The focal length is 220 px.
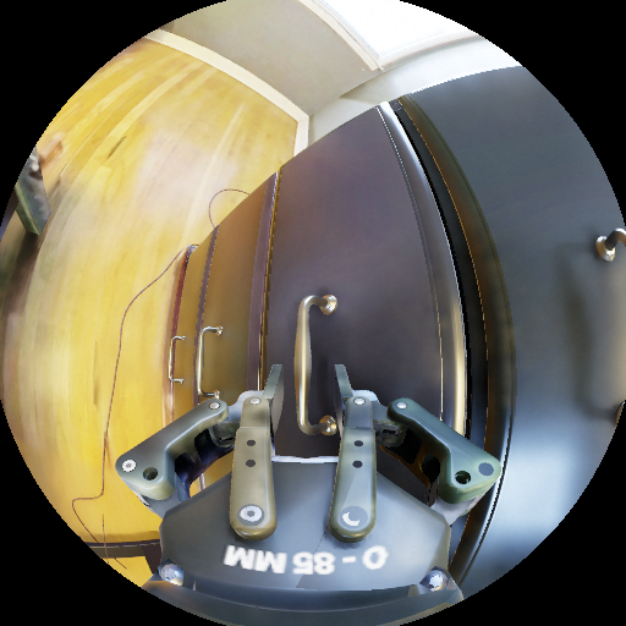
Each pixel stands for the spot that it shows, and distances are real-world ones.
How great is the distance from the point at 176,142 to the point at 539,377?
3.892 ft

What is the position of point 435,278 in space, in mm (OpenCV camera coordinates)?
(78, -22, 125)

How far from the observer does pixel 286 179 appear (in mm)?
271

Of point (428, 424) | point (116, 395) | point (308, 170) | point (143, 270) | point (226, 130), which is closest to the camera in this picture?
point (428, 424)

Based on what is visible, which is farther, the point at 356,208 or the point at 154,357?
the point at 154,357

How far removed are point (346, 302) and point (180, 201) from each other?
2.718ft

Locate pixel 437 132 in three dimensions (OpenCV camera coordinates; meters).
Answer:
(0.111, -0.161, 0.131)

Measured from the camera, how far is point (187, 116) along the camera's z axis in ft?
2.17

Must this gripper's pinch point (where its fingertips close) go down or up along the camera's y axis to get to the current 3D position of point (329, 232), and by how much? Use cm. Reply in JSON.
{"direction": "up", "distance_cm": 11.5}

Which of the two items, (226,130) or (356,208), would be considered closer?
(356,208)

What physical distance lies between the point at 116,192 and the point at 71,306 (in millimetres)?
404

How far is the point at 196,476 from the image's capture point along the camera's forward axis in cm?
6.9

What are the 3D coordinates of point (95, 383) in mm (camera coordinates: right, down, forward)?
(-608, 197, 393)

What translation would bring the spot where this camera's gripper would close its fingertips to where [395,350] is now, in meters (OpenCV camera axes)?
(0.056, -0.017, -0.004)

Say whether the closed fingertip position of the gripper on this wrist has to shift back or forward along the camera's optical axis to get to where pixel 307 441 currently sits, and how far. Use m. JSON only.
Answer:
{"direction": "forward", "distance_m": 0.028}

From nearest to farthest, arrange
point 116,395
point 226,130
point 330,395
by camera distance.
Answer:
point 330,395 < point 116,395 < point 226,130

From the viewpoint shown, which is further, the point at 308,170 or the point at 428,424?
the point at 308,170

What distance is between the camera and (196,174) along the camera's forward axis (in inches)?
28.11

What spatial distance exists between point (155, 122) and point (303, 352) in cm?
116.3

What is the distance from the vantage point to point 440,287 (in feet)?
0.40

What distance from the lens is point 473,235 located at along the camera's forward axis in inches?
4.44

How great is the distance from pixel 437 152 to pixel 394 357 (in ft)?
0.57

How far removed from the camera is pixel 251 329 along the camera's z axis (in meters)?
0.26

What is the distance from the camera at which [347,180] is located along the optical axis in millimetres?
191

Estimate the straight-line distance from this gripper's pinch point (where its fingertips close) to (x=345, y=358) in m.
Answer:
0.03

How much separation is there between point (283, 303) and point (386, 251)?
11.4 cm

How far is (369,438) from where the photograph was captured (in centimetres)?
6.6
